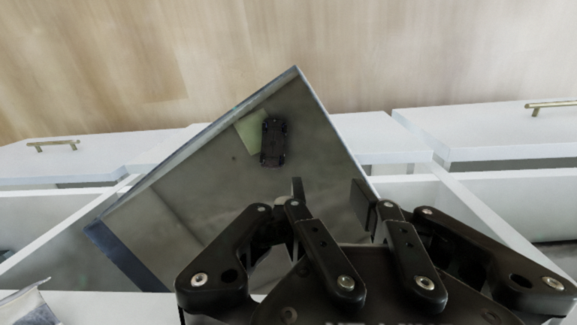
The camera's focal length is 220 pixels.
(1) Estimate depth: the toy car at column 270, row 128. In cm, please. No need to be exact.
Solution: 29 centimeters
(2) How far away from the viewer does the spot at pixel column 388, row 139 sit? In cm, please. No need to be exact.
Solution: 38 centimeters
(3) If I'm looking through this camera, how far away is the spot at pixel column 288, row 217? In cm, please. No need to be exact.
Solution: 11 centimeters
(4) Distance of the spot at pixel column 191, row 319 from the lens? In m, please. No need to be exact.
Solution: 0.07 meters
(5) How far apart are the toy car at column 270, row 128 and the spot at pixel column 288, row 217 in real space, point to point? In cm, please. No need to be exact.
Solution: 19 centimeters
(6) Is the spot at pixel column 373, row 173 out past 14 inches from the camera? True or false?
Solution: True
